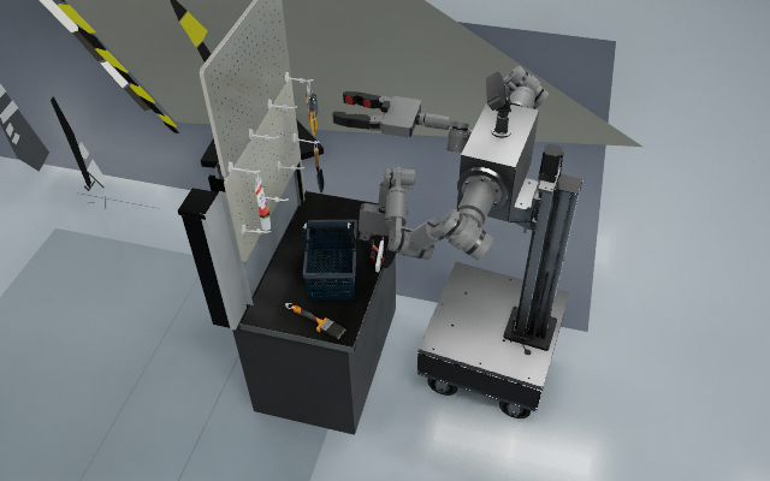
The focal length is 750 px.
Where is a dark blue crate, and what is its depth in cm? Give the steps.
Pixel: (308, 244)
Edges: (330, 220), (330, 299)
Size in pixels = 299 - 220 = 79 px
Real size ≈ 32.0 cm
Depth = focal length × real size / size in pixels = 750 × 32.0 / 79 = 303.8 cm
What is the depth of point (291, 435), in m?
3.236
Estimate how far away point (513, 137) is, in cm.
244.0
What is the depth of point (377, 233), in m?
2.852
